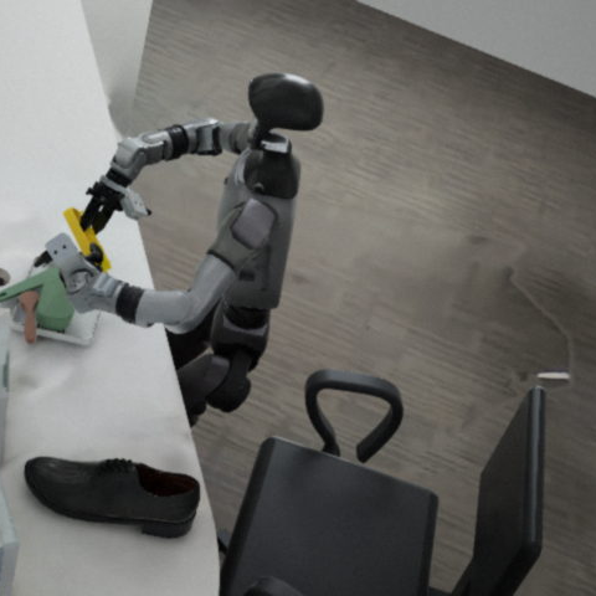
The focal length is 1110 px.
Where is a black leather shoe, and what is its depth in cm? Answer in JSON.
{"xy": [73, 481], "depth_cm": 182.9}
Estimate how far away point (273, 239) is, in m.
2.033
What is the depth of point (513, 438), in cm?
223.5
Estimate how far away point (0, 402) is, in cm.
177.8
